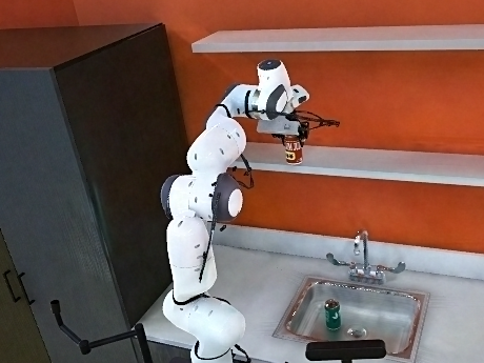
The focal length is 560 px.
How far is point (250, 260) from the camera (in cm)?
235.7
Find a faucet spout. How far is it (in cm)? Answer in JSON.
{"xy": [358, 240], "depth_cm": 199.7}
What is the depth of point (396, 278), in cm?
213.9
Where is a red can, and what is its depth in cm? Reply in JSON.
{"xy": [294, 156], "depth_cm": 187.2}
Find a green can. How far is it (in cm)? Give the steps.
Location: (333, 307)
Endpoints: (331, 298), (334, 329)
Size in pixels = √((334 − 331)² + (329 − 298)²) = 31 px
True size ≈ 11.2 cm
Depth = focal length × true size ÷ size in pixels = 560 × 11.2 ÷ 31 = 202.3 cm
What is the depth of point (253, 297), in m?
2.13
